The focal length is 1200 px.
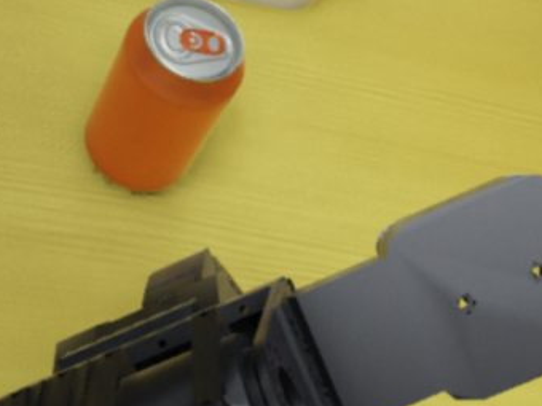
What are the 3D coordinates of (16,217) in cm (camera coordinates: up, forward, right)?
(-0.8, 65.9, -14.1)

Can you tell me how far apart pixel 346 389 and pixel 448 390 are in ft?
0.083

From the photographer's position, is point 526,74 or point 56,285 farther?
point 526,74

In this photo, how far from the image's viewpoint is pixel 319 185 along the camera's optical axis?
748 mm

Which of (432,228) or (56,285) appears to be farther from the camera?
(56,285)

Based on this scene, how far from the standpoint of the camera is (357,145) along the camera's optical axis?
0.775 m

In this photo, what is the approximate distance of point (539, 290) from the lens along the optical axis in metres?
0.302

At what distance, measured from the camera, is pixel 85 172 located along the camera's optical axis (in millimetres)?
690

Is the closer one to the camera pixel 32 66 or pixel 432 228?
pixel 432 228

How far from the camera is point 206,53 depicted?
618 millimetres

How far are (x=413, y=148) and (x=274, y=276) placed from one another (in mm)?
148

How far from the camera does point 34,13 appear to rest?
0.731m

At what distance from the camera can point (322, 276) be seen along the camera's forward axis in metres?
0.716

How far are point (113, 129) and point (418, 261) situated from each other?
1.225ft

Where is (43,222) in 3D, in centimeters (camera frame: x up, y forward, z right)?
(-1.1, 66.4, -12.7)

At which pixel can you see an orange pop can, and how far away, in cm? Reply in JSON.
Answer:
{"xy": [160, 85], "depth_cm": 60.8}

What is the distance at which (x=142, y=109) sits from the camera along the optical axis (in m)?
0.624

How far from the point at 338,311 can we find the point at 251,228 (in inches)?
16.25
